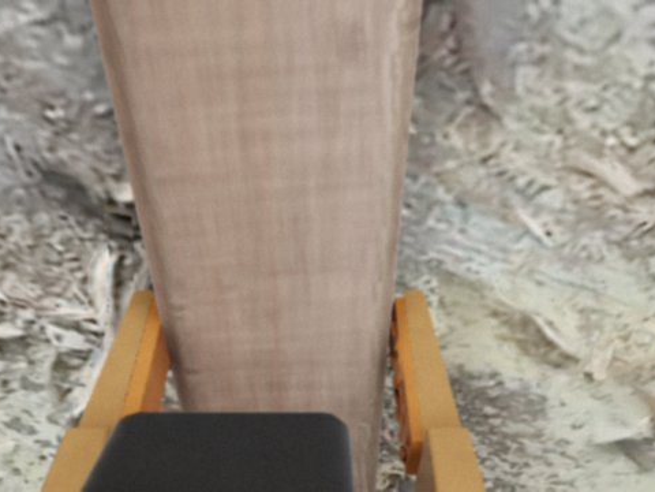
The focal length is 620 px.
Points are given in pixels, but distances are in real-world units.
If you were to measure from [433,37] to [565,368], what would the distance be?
0.347ft

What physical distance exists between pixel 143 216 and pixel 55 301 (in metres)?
0.076

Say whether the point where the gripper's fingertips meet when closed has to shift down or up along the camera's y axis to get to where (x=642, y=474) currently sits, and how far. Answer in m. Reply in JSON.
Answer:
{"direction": "down", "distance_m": 0.066}

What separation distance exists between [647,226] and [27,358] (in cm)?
17.3

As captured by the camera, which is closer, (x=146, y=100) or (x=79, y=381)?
(x=146, y=100)

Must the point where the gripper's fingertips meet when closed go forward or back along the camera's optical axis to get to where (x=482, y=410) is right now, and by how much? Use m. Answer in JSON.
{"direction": "forward", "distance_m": 0.061}

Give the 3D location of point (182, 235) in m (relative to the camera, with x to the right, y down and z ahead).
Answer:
(-0.026, -0.002, 0.110)

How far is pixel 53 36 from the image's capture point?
12.3cm

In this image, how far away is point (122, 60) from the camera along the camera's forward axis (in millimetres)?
90

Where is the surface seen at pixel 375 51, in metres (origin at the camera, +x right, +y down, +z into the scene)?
(0.007, -0.028, 0.089)

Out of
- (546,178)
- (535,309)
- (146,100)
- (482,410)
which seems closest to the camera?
(146,100)

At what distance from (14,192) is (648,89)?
0.473ft

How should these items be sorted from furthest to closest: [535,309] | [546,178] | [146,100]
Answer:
[535,309] → [546,178] → [146,100]

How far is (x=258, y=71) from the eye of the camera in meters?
0.091

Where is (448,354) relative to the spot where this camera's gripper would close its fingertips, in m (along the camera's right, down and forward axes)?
(0.046, 0.017, 0.045)

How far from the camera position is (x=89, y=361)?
7.22 inches

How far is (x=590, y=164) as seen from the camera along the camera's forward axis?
0.141m

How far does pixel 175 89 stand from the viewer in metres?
0.093

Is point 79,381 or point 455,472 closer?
point 455,472

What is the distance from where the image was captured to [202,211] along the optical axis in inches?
4.21

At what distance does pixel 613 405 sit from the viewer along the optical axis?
0.197m

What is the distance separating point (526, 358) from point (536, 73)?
0.283ft

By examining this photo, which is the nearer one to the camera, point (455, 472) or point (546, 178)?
point (455, 472)

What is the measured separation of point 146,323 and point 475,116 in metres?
0.082

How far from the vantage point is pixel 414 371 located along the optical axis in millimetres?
118

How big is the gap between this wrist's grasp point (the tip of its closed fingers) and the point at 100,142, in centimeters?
5.6

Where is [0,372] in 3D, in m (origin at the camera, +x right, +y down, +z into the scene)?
(-0.094, 0.036, 0.178)
